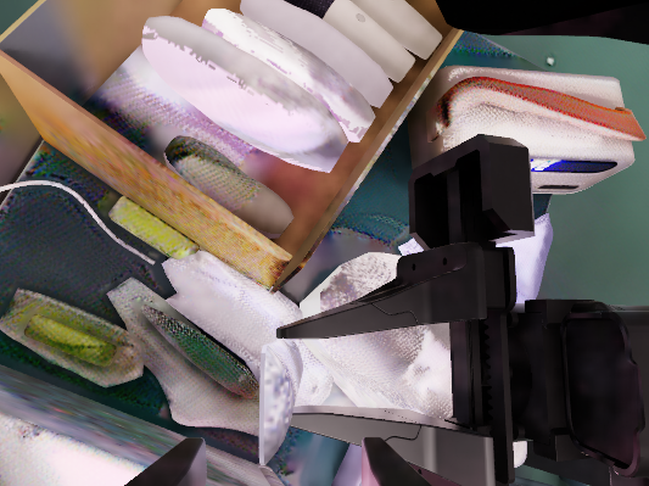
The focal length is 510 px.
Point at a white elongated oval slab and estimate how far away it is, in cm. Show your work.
Location: (306, 133)
Edges: (142, 34), (342, 154)
Span in pixels = √((342 - 142)² + (154 - 34)²) = 233 px
Real span ≈ 15.0 cm
Depth = focal length × real span / span in pixels = 510 × 15.0 / 233 = 32.8 cm
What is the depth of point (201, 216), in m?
0.299
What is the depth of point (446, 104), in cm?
36.4
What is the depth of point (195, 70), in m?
0.329
